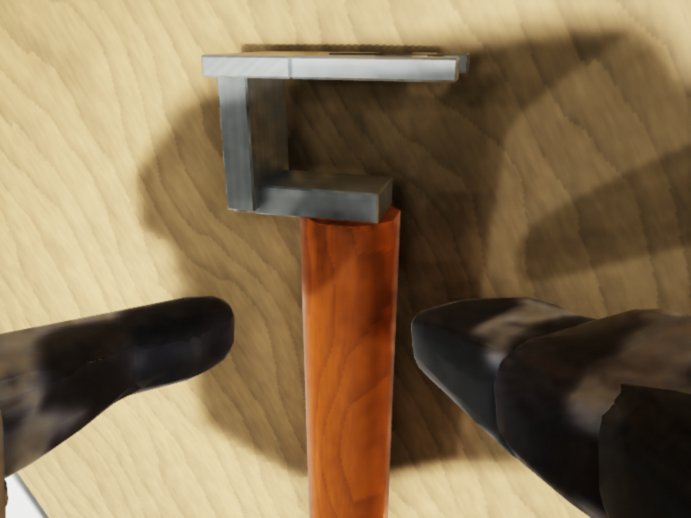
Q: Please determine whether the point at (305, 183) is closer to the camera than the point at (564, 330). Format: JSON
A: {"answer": false}
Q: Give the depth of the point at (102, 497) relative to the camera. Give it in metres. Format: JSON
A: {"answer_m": 0.151}
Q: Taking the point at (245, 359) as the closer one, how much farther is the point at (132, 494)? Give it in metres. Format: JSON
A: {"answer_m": 0.025}
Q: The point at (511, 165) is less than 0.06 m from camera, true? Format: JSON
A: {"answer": false}
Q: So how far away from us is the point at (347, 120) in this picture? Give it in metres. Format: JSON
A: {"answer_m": 0.098}
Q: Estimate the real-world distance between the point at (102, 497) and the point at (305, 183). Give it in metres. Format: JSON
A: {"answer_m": 0.118}
